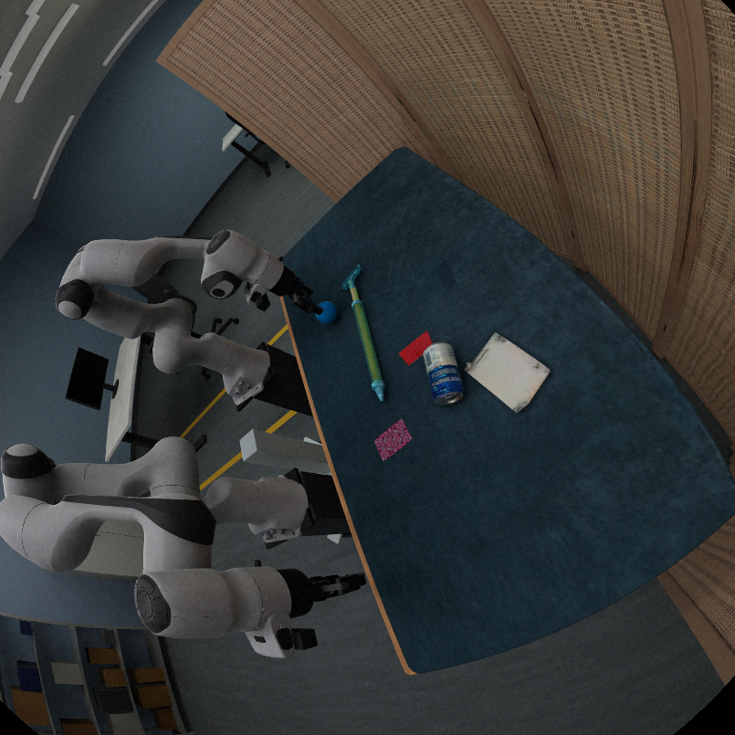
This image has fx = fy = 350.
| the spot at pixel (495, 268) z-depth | 72.8 cm |
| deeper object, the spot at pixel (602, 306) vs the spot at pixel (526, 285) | the spot at pixel (526, 285) |
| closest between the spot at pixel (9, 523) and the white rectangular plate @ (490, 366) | the spot at pixel (9, 523) |
